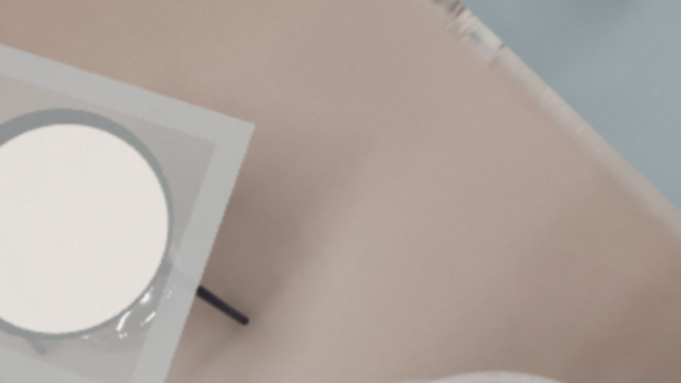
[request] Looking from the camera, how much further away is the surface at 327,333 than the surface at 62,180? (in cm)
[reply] roughly 11.2 cm
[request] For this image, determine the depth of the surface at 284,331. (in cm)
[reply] roughly 40.1 cm
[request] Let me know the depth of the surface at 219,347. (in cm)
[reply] roughly 39.7 cm
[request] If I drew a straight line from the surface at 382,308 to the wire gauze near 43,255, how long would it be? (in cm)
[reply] roughly 19.0 cm
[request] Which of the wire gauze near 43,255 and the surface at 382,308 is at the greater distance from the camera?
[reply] the surface at 382,308
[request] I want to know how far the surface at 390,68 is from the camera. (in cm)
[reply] roughly 44.1 cm
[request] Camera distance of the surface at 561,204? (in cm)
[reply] roughly 42.4 cm
